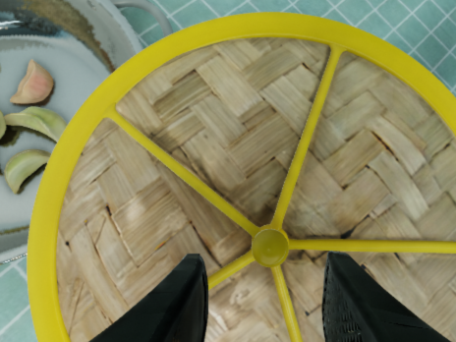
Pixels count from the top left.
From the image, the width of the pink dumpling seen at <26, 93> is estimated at 2.9 cm.
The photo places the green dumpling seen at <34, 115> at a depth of 30.5 cm.
